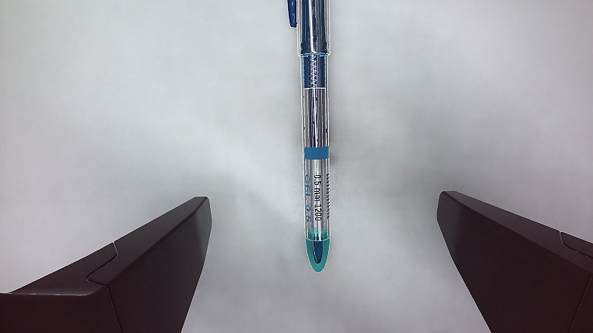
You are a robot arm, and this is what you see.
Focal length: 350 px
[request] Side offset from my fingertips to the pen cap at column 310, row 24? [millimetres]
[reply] 4 left
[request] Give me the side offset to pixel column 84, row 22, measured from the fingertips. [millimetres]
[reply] 89 left
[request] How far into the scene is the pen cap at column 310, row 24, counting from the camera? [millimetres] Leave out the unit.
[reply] 121
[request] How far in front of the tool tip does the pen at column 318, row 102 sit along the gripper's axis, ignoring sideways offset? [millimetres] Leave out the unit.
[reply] 29
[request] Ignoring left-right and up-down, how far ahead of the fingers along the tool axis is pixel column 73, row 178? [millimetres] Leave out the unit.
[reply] 33
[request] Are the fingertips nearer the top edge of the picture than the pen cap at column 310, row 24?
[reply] no
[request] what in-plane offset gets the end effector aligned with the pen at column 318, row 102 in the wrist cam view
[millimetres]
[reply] 1 left / 28 up
